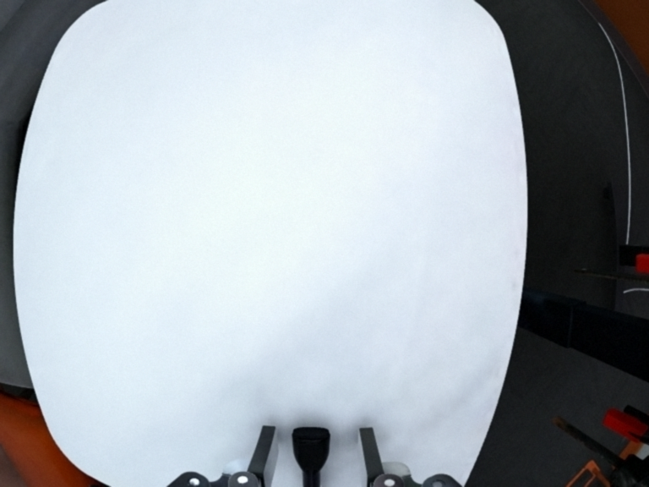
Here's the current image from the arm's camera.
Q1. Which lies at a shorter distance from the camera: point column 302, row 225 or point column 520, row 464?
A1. point column 302, row 225

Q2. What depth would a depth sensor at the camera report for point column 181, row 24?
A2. ~123mm

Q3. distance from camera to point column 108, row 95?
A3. ~123mm

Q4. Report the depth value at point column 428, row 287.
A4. ~128mm

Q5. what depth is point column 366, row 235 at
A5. ~127mm

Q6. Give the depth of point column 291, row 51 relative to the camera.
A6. ~124mm

